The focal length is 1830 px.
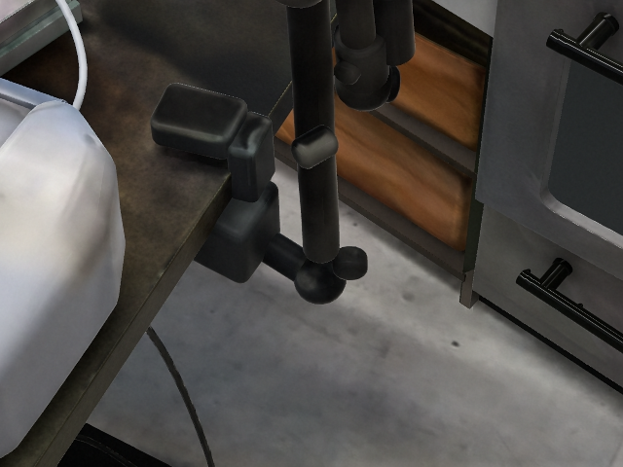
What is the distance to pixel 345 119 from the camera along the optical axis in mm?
1614

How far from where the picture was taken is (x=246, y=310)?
5.499 feet

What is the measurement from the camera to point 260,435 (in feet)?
5.28

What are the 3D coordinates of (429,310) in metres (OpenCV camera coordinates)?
(0.108, 0.071, 1.675)

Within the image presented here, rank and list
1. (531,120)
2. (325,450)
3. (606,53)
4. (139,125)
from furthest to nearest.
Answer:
(325,450), (531,120), (606,53), (139,125)

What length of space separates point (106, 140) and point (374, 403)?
2.469ft

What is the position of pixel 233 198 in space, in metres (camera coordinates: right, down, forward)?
(-0.040, -0.017, 0.925)

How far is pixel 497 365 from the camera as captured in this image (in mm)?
1645

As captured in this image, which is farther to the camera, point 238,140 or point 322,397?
point 322,397

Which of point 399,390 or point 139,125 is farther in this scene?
point 399,390

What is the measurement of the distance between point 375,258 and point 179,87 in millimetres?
817

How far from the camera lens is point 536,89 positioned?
1314 millimetres

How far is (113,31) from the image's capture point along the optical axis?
37.54 inches

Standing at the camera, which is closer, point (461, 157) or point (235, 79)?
point (235, 79)

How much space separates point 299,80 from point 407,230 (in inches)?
33.87

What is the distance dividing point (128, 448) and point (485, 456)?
31.1 cm

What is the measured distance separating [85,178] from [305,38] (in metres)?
0.12

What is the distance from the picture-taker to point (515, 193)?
4.696 feet

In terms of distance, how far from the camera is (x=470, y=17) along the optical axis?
1.32m

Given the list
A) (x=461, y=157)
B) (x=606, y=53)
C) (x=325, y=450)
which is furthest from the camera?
(x=325, y=450)

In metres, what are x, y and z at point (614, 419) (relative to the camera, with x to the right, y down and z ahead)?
(0.268, 0.165, 1.616)

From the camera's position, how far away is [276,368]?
1.65 m

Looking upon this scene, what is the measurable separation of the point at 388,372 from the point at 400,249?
0.13 meters
